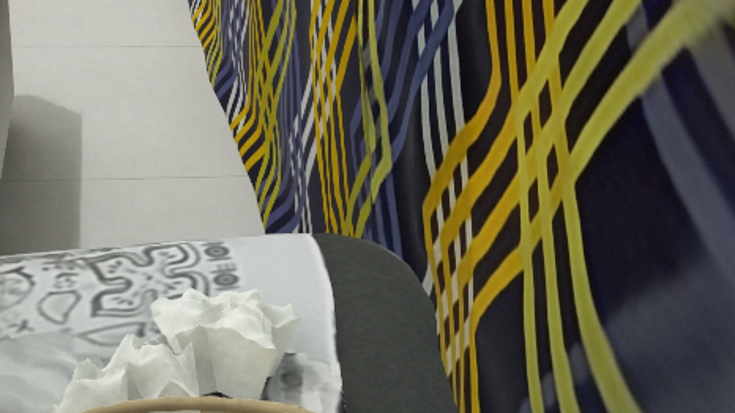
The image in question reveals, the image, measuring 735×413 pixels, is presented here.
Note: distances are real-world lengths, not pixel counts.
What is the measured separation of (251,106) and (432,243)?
0.691 m

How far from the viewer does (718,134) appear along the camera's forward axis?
0.499m

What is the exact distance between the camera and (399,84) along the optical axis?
0.864m

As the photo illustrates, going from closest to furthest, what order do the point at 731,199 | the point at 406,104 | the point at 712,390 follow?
the point at 731,199 → the point at 712,390 → the point at 406,104

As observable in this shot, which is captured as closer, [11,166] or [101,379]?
[101,379]

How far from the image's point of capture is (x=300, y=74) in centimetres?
117.7

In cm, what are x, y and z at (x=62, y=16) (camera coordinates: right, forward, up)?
(-46.9, 182.9, 29.2)

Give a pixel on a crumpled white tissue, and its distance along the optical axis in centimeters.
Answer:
[240, 346], 38.4 centimeters

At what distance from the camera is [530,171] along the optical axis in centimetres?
62.4

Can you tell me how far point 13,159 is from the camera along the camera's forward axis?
1400 millimetres

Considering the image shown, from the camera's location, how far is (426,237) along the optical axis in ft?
2.664

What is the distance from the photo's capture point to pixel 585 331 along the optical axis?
1.875ft

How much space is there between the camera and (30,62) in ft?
5.453

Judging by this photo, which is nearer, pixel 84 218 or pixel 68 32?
pixel 84 218

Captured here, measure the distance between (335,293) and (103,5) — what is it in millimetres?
1524

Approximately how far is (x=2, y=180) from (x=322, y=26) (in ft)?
1.621

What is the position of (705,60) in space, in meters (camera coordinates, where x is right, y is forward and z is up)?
(0.137, 0.486, 0.059)

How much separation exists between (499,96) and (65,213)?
0.750m
